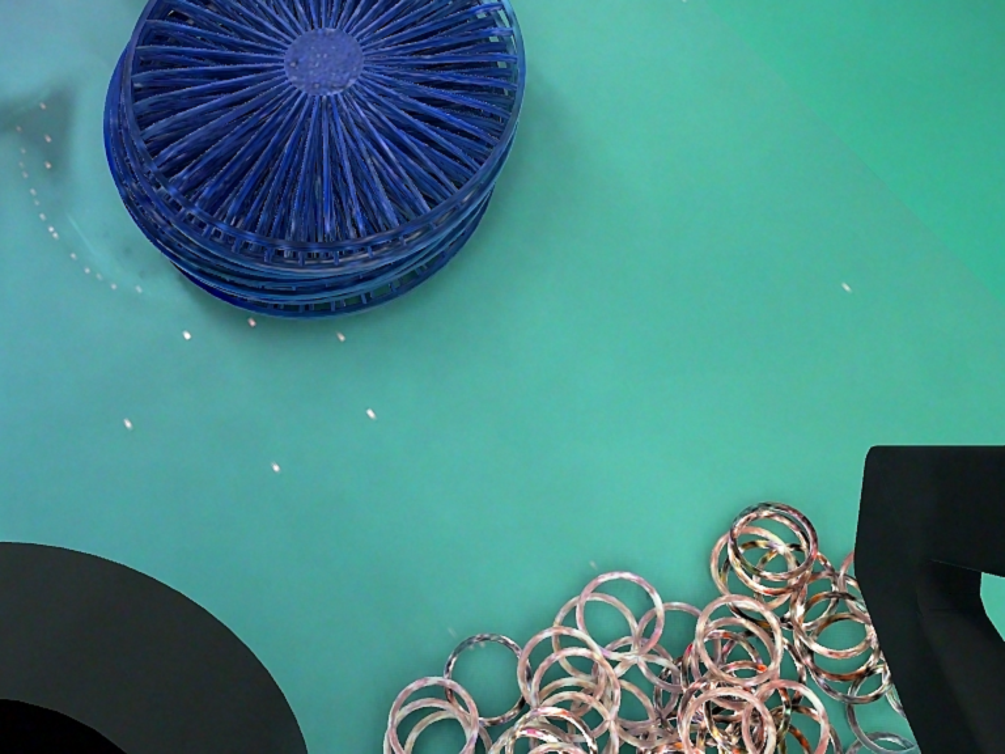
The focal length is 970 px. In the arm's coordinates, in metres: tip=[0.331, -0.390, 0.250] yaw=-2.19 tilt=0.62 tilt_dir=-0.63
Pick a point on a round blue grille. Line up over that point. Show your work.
Round blue grille: at (270, 308)
Where the gripper would land: (477, 636)
Offset right in the image ~ -0.079 m
Offset up in the image ~ 0.121 m
Image right, in the arm's axes = (cos(yaw), sin(yaw)) = (cos(-2.19), sin(-2.19)) = (-0.580, -0.814)
Image up, in the arm's axes = (-sin(yaw), cos(yaw)) = (0.814, -0.580)
Move = offset right * image right + offset up * image up = -0.079 * (-0.580, -0.814) + 0.121 * (0.814, -0.580) = (0.144, -0.006) m
New position = tip + move = (0.331, -0.390) + (0.144, -0.006) = (0.475, -0.396) m
Length of the move = sqrt(0.144**2 + (-0.006)**2) = 0.144 m
Lined up to begin with (within 0.02 m)? 0.144 >= 0.02, so no
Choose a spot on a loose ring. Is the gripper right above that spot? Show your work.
Loose ring: at (702, 619)
Where the gripper would land: (477, 636)
Offset right in the image ~ 0.076 m
Offset up in the image ~ 0.005 m
Image right, in the arm's axes = (cos(yaw), sin(yaw)) = (cos(-2.19), sin(-2.19)) = (-0.580, -0.814)
Image up, in the arm's axes = (-sin(yaw), cos(yaw)) = (0.814, -0.580)
Move = offset right * image right + offset up * image up = 0.076 * (-0.580, -0.814) + 0.005 * (0.814, -0.580) = (-0.040, -0.065) m
New position = tip + move = (0.331, -0.390) + (-0.040, -0.065) = (0.291, -0.455) m
Length of the move = sqrt((-0.040)**2 + (-0.065)**2) = 0.076 m
Lined up (within 0.02 m)? 0.076 >= 0.02, so no
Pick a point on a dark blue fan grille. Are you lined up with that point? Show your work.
Dark blue fan grille: at (326, 68)
Where the gripper would land: (477, 636)
Offset right in the image ~ -0.054 m
Offset up in the image ~ 0.196 m
Image right, in the arm's axes = (cos(yaw), sin(yaw)) = (cos(-2.19), sin(-2.19)) = (-0.580, -0.814)
Image up, in the arm's axes = (-sin(yaw), cos(yaw)) = (0.814, -0.580)
Move = offset right * image right + offset up * image up = -0.054 * (-0.580, -0.814) + 0.196 * (0.814, -0.580) = (0.191, -0.070) m
New position = tip + move = (0.331, -0.390) + (0.191, -0.070) = (0.522, -0.460) m
Length of the move = sqrt(0.191**2 + (-0.070)**2) = 0.203 m
Lined up (within 0.02 m)? 0.203 >= 0.02, so no
